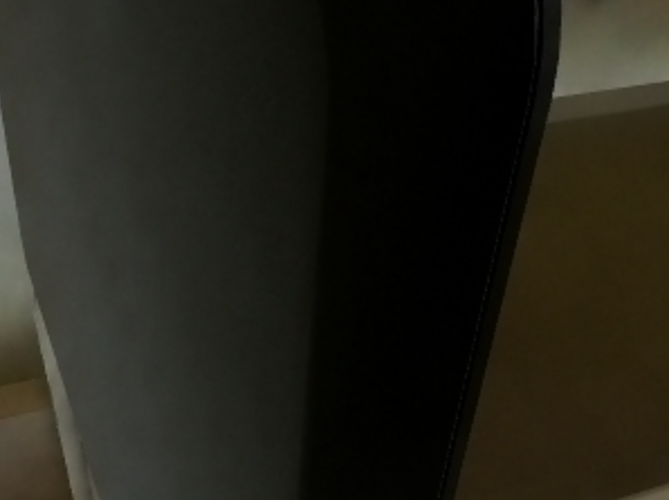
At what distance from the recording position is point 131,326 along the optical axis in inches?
4.96

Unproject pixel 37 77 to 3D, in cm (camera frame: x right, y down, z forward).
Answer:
(-6.2, -3.6, 17.6)

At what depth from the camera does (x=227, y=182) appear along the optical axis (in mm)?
71

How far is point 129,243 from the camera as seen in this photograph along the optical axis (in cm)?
11.6

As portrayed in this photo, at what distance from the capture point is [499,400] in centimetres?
23.5

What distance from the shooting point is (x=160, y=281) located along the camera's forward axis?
0.334 ft

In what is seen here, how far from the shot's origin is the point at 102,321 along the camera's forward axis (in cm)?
15.4

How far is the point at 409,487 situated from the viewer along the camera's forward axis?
0.218 feet

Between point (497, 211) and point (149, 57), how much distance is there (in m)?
0.05

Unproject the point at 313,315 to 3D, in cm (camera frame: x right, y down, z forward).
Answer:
(-0.2, 0.5, 5.9)

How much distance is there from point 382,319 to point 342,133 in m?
0.01

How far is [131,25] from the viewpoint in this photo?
0.09m

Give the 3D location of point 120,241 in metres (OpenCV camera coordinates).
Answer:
(-0.031, -0.001, 0.122)

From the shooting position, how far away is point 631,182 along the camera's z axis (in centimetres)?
37.1
